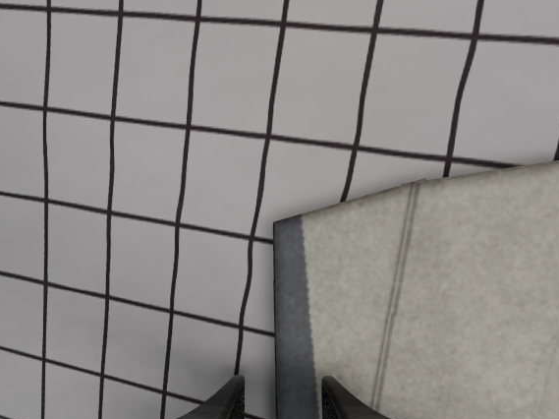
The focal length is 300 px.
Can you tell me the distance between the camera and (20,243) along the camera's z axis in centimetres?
17.4

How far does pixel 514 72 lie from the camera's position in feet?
0.40

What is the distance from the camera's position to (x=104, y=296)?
0.550 feet

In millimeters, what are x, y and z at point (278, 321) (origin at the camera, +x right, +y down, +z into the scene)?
(0, 54, 145)

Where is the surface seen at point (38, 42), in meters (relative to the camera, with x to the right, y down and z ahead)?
(-0.124, -0.085, 0.159)

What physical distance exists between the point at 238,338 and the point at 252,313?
0.02m

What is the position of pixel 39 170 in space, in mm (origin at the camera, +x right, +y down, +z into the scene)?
(-131, -21, 167)

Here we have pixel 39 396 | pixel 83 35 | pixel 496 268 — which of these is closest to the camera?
pixel 496 268

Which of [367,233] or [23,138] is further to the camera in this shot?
[23,138]

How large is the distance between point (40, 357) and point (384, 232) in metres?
0.21

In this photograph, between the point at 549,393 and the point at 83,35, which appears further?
the point at 83,35

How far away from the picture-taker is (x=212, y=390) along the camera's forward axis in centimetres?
16.1

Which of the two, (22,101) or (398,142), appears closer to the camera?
(398,142)

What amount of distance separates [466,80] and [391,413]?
15.2 centimetres

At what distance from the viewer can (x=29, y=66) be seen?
0.16 m

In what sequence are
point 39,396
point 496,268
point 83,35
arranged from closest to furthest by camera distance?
point 496,268, point 83,35, point 39,396

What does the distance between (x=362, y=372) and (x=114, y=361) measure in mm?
137

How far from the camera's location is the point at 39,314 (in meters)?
0.18

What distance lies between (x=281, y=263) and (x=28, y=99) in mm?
159

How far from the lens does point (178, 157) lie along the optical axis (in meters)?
0.15

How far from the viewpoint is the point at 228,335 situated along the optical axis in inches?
6.15

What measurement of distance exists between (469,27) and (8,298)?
275mm

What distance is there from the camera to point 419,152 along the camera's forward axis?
0.431 ft
